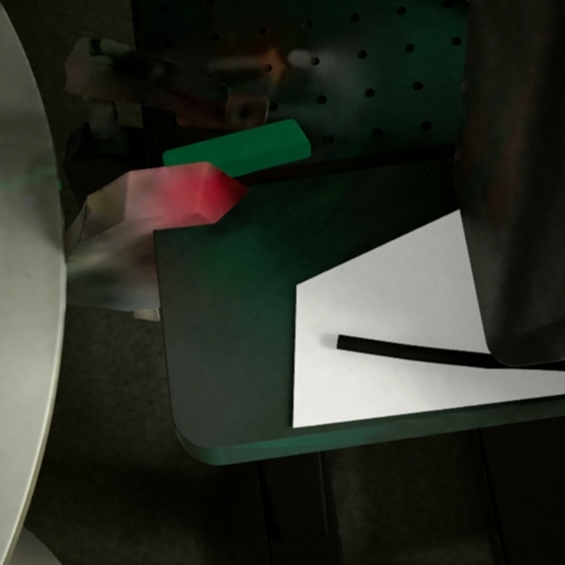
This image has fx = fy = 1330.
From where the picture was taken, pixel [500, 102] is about 50.7 cm away.
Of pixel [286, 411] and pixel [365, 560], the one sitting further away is pixel [365, 560].
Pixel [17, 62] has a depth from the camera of 76.2 cm.
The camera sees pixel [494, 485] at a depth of 152.2 cm.
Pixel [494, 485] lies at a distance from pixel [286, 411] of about 94.4 cm.
